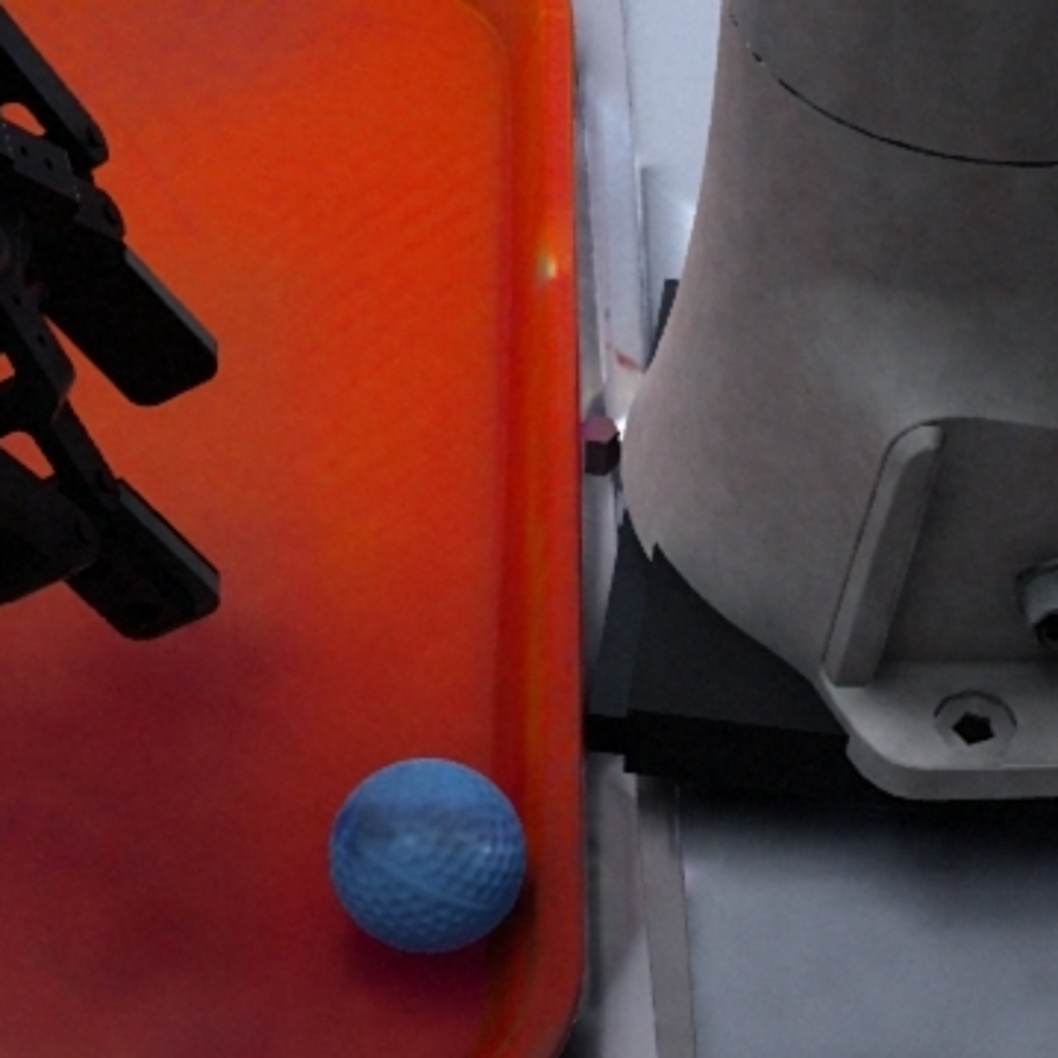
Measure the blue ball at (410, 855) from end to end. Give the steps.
Physical span ~ 4.0 cm
Edges: (329, 855), (526, 855)
Span in pixels = 526 - 329 = 197 px
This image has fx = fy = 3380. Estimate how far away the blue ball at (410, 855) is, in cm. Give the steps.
Depth = focal length * physical span / span in pixels = 3380 * 4.0 / 197 = 68.6 cm
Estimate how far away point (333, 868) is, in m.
0.701
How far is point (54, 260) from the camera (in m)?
0.697
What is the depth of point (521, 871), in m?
0.697
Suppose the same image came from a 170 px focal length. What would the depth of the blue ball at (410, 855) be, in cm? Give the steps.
Depth = focal length * physical span / span in pixels = 170 * 4.0 / 197 = 3.5 cm
